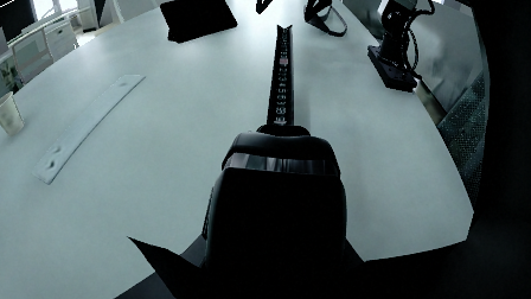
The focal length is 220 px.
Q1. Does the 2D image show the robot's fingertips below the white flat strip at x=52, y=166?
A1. Yes.

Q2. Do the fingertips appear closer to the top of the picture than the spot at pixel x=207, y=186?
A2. No.

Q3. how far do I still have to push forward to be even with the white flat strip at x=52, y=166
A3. 8.5 centimetres.

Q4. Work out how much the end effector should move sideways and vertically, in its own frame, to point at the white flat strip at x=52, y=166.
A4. Left: 32.6 centimetres, then down: 6.5 centimetres.

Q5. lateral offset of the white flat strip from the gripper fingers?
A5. Left: 32.6 centimetres.

